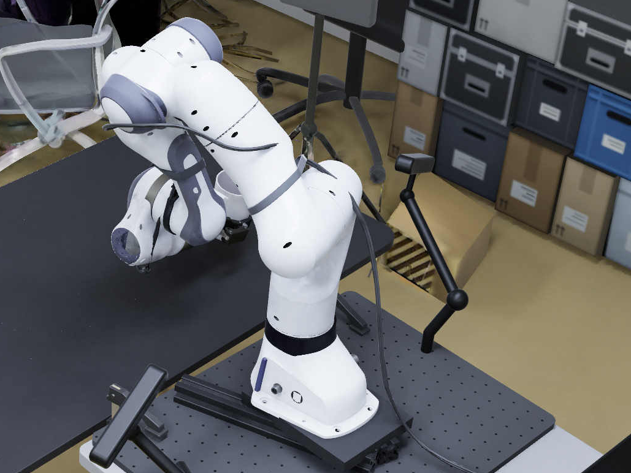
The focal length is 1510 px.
Camera-to-point at (141, 279) range (m)? A rough figure will do.

Its depth is about 2.9 m.

Pick the nearer of the point at (191, 56) and the point at (100, 143).

The point at (191, 56) is in front.

please estimate depth for the point at (92, 440)
In m, please. A rough figure will do.

I'd say 2.5 m.

Tell me how far into the scene the point at (238, 116) sits, measured from the camera. In m, please. A rough figure will do.

About 2.3 m from the camera.

Give the depth of the point at (157, 154) relative to the camera. In m, please. A rough figure will do.

The point at (157, 154) sits about 2.5 m away.

